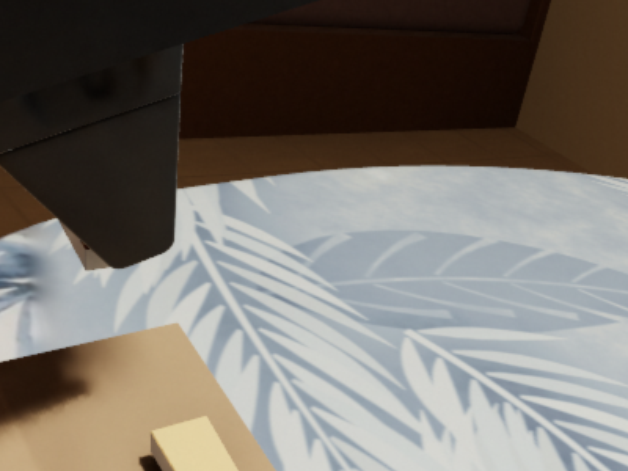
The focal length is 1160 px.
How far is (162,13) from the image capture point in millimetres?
93

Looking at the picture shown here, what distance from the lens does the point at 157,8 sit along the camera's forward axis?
0.303ft

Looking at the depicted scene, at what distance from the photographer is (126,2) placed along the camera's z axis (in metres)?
0.091

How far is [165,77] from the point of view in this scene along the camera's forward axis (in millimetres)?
173

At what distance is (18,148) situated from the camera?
0.562 ft

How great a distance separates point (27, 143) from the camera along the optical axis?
0.561 feet

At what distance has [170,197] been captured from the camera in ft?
0.629

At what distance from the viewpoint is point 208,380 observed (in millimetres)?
218

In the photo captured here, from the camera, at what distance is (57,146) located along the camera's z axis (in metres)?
0.174
